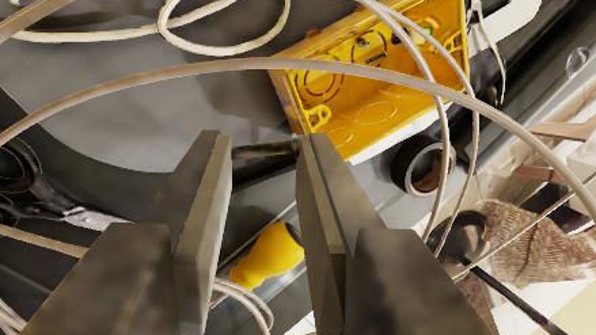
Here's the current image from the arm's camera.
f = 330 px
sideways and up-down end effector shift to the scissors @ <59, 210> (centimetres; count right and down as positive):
-11.2, 6.6
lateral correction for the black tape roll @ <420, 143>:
right
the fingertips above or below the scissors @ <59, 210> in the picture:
above
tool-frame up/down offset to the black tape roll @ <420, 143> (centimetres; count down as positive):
6.0
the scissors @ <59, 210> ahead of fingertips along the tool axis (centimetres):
7.7
